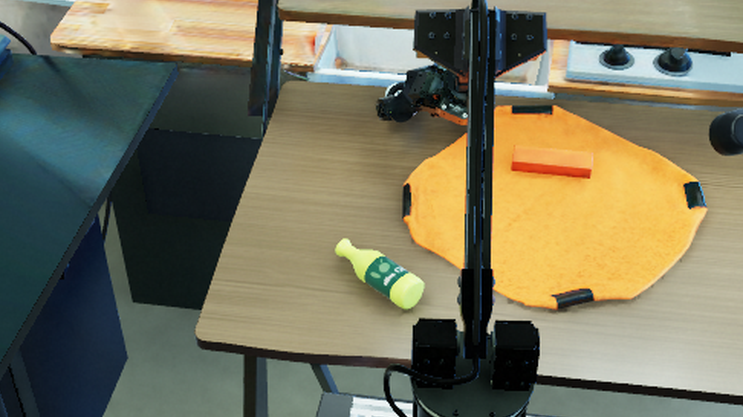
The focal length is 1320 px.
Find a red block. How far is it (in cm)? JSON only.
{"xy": [561, 158], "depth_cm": 142.9}
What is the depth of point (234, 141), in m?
2.02
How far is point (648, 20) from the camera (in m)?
1.42
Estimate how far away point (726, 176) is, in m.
1.43
